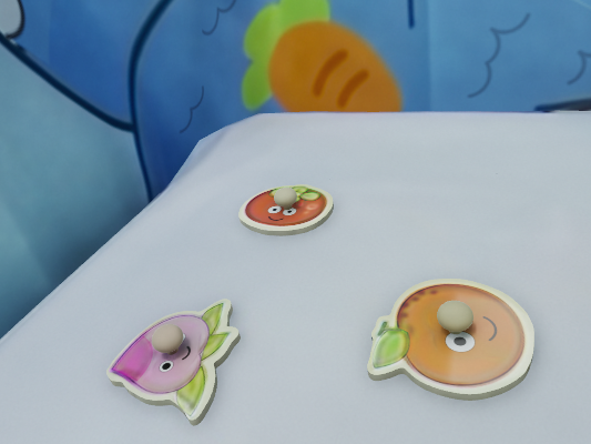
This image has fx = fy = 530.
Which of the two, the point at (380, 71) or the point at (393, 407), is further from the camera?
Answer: That's the point at (380, 71).
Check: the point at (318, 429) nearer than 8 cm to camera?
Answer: Nope
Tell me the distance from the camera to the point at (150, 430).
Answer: 19.0 cm.
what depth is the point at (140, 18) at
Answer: The camera is 34.6 cm from the point at (140, 18).
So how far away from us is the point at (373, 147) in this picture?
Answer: Maybe 34.4 cm.
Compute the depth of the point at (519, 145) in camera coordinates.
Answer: Somewhere near 31.2 cm.
